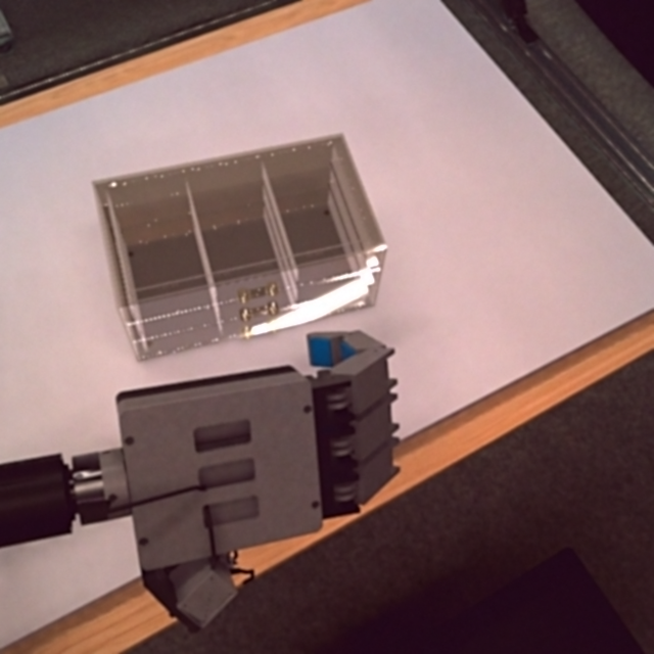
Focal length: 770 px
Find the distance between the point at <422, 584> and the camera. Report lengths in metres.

1.264

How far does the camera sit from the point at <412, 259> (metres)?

0.788

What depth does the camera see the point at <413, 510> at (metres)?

1.320

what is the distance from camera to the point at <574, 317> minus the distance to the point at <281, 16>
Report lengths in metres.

-0.202

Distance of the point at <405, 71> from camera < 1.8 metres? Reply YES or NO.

YES

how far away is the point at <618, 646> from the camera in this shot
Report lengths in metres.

0.888

